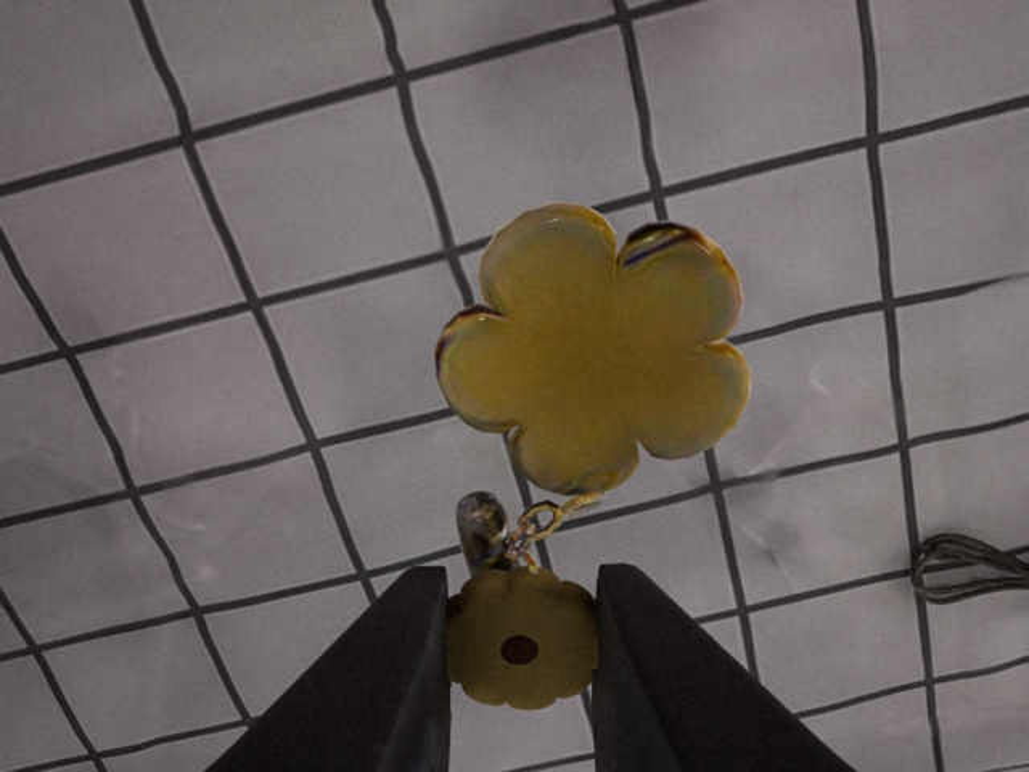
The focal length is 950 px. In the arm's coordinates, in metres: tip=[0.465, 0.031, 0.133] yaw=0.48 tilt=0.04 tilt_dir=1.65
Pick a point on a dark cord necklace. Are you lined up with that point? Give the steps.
Dark cord necklace: pixel (1023, 584)
Where the gripper would land: (506, 207)
Offset right in the image ≈ 0.133 m
Offset up in the image ≈ -0.098 m
Image right, in the arm's axes = (cos(yaw), sin(yaw)) = (cos(0.48), sin(0.48)) = (0.887, 0.462)
Image up, in the arm's axes = (-sin(yaw), cos(yaw)) = (-0.462, 0.887)
Move = offset right * image right + offset up * image up = 0.133 * (0.887, 0.462) + (-0.098) * (-0.462, 0.887) = (0.163, -0.025) m
New position = tip + move = (0.465, 0.031) + (0.163, -0.025) = (0.628, 0.006) m
Distance to move = sqrt(0.163^2 + (-0.025)^2) = 0.165 m
Lined up (within 0.02 m)? 0.165 >= 0.02, so no
